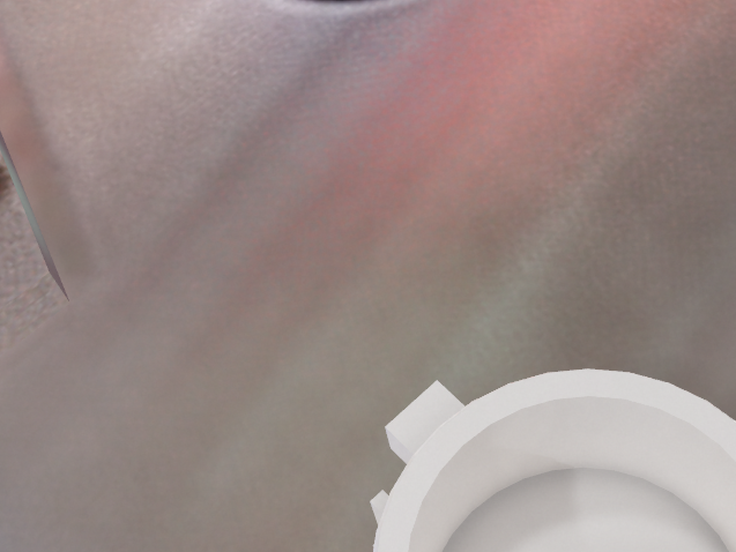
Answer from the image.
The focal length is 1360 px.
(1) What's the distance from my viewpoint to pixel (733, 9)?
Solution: 18.1 centimeters
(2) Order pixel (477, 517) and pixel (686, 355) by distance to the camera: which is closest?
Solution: pixel (477, 517)
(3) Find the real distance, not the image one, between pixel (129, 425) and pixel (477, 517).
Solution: 5.3 centimeters
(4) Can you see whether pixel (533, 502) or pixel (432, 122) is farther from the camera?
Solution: pixel (432, 122)
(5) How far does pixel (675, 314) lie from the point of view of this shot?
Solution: 16.0 centimeters
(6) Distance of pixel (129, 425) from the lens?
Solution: 16.2 centimeters
